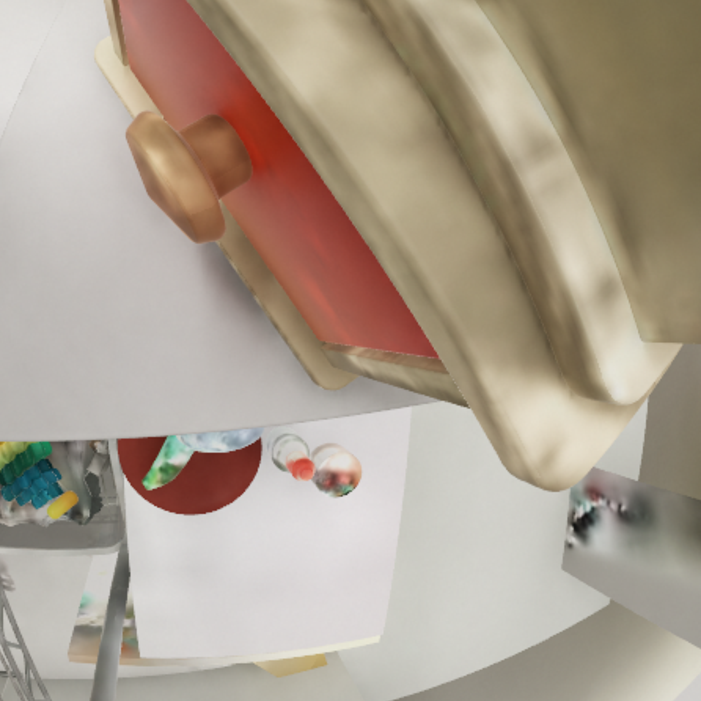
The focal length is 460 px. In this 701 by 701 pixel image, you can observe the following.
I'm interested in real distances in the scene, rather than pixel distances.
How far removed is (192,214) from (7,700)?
1416 mm

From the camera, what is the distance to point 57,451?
623 mm

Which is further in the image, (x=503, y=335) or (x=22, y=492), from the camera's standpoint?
(x=22, y=492)

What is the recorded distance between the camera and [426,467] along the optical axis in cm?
116.6

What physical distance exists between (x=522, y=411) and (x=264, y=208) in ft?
0.278

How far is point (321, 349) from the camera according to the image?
0.541ft

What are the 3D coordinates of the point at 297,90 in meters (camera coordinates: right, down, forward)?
(-0.005, -0.030, 0.047)

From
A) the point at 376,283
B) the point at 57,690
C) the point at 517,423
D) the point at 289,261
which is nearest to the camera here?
the point at 517,423

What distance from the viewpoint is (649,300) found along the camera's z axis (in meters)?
0.050

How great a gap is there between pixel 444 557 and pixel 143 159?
4.394 feet

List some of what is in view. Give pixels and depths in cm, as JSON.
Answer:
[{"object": "plastic toy", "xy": [18, 478], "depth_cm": 51.2}]

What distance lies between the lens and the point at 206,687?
3.083 feet

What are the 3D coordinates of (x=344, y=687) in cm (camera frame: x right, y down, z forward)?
(1.9, 84.4, 95.4)

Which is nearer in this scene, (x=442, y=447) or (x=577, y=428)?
(x=577, y=428)

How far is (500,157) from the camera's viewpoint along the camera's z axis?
0.157ft

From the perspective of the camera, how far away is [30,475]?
52.7 cm

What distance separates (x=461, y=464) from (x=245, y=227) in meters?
1.165

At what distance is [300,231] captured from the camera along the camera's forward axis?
0.344 ft
